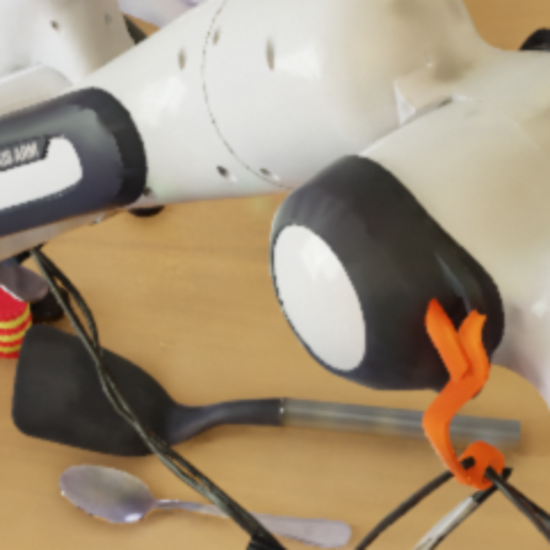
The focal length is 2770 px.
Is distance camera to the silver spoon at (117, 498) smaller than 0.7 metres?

no

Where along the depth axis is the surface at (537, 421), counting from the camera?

roughly 1.85 metres

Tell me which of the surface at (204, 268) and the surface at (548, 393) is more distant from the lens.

the surface at (204, 268)

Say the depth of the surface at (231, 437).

roughly 1.84 metres

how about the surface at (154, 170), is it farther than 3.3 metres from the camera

no

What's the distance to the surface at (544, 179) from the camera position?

roughly 1.20 metres

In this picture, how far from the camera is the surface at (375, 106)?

roughly 1.25 metres

